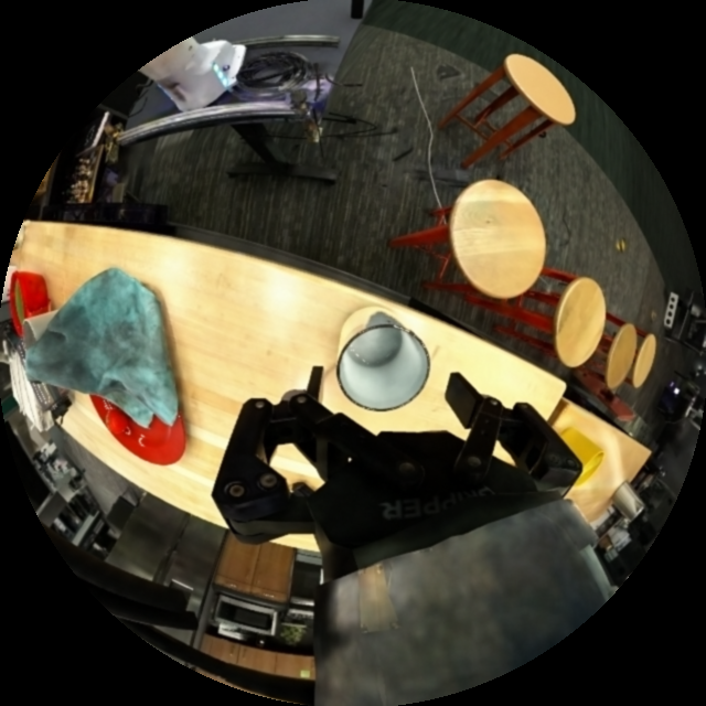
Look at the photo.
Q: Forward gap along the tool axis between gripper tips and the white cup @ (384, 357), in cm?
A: 9.9 centimetres.
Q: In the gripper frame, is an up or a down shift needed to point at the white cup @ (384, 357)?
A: Down.
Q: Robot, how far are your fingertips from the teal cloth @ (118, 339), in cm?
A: 35.5 centimetres.
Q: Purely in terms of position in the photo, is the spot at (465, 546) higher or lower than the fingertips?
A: Lower.
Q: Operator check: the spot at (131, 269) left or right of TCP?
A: Left.
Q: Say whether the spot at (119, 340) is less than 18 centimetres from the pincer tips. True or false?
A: False.
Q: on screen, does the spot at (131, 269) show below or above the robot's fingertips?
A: Above.
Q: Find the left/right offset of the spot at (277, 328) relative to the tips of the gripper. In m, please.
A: 0.103 metres left.
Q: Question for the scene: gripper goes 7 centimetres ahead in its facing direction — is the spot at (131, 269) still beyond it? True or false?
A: True.
